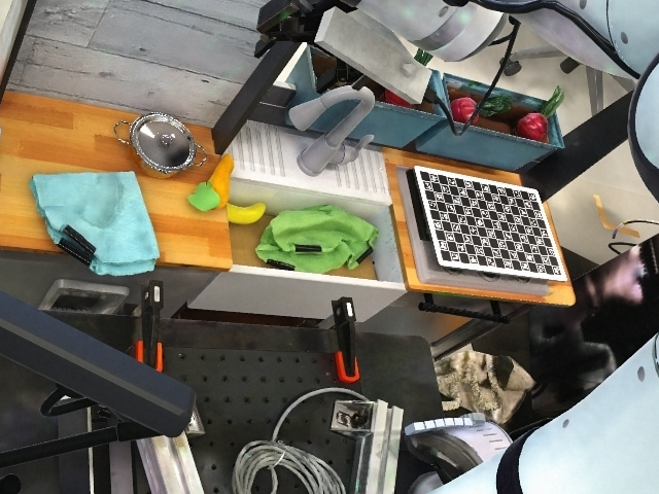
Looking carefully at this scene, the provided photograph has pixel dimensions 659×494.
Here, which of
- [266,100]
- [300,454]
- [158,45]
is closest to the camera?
[300,454]

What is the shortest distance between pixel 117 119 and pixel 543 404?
4.651 ft

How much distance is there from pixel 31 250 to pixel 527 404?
4.947ft

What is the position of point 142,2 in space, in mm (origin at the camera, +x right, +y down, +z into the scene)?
(-239, -313, 1067)

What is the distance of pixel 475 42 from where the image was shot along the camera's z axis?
760 millimetres

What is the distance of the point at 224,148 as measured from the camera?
1302 millimetres

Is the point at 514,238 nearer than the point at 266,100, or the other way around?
the point at 266,100

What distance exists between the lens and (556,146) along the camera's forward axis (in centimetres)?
150.8

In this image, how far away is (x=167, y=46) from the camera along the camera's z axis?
1.148 metres

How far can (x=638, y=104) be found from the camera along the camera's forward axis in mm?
439

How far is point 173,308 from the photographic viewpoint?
1.349 meters

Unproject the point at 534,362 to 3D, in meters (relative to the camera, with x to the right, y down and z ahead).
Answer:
(0.554, 0.313, 2.271)

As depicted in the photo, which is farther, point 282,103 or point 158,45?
point 282,103

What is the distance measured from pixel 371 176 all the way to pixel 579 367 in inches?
37.53

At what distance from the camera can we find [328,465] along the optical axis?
3.275ft

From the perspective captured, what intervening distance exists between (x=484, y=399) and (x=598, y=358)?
296 millimetres

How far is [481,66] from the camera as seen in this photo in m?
2.804

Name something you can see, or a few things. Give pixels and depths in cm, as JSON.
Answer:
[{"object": "light blue cloth", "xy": [77, 207], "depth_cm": 113.1}, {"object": "orange toy vegetable", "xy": [216, 197], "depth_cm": 122.6}, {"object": "green cloth", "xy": [336, 241], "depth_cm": 145.4}, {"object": "checkerboard marker board", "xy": [467, 212], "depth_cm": 149.4}, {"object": "steel pot lid", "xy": [151, 135], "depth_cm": 122.1}, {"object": "yellow banana", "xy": [240, 218], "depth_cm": 137.3}]
